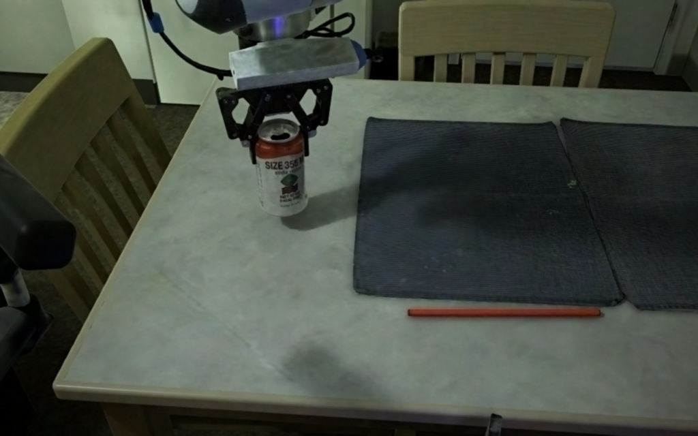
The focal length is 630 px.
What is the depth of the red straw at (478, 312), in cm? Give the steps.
Actual size ≈ 22.9 cm
Edges: (407, 312), (600, 312)
Apparent size = 600 − 407 = 193 px
Distance = focal length × actual size ÷ apparent size = 630 × 22.9 ÷ 193 = 74.8 cm
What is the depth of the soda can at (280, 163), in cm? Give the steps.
Actual size ≈ 12.9 cm
Edges: (277, 118), (284, 216)
Apparent size = √((284 − 277)² + (216 − 118)²) = 98 px
Distance = focal length × actual size ÷ apparent size = 630 × 12.9 ÷ 98 = 82.9 cm
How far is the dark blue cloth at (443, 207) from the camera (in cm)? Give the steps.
Actual size ≈ 33.5 cm
Edges: (357, 204), (590, 214)
Apparent size = √((590 − 357)² + (214 − 204)²) = 233 px
Distance = focal length × actual size ÷ apparent size = 630 × 33.5 ÷ 233 = 90.6 cm
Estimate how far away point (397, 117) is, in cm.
111.8
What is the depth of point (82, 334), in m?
0.721
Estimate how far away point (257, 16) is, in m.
0.561
